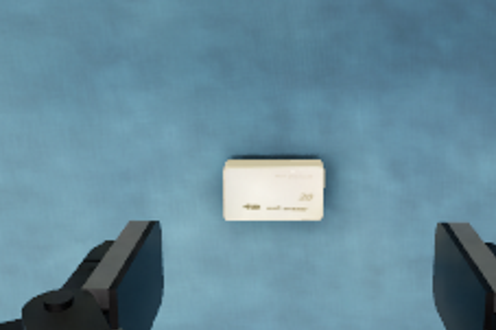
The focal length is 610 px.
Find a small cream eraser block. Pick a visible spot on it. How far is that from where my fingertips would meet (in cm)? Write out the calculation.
Where the fingertips would meet: pixel (297, 258), depth ≈ 14.9 cm
Small cream eraser block: pixel (254, 195), depth ≈ 26.4 cm
Forward = object depth - fingertip depth = 26.4 - 14.9 = 11.5 cm
Right of the fingertips ≈ -1.5 cm
Down from the fingertips ≈ 0.0 cm
Distance = √(forward² + right² + down²) = √(11.5² + (-1.5)² + 0.0²) = 11.6 cm
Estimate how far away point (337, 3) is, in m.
0.262
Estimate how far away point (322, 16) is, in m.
0.263
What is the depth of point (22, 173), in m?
0.278
